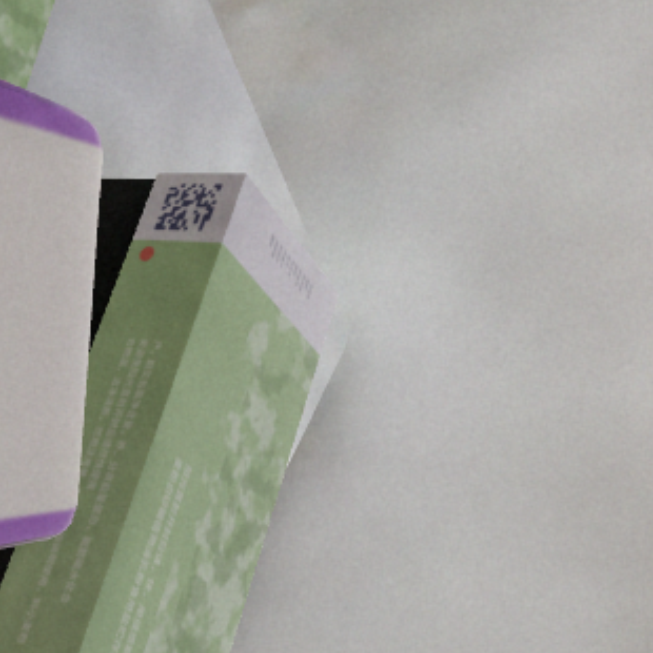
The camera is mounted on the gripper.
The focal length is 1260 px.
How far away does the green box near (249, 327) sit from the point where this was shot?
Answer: 14.5 inches
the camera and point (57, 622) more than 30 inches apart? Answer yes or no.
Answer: No
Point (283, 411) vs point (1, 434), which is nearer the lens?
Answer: Point (1, 434)
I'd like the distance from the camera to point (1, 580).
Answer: 12.9 inches
